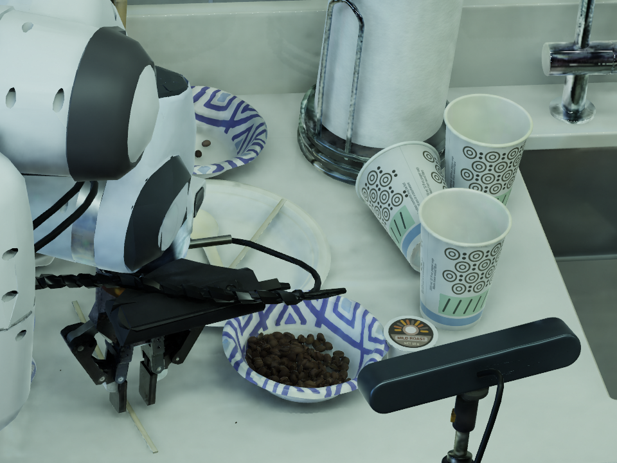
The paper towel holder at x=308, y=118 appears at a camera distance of 2.88 meters.
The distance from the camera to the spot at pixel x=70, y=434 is 2.52 meters.
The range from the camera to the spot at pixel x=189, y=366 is 2.60 meters.
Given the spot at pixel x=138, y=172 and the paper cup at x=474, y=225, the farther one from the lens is the paper cup at x=474, y=225.
